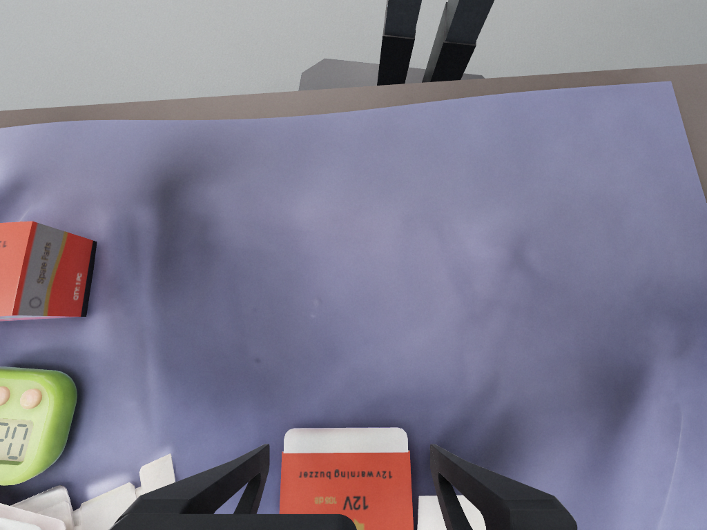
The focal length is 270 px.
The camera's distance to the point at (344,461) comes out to 17 cm.
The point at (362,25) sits 117 cm from the camera.
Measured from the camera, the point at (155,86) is 109 cm away.
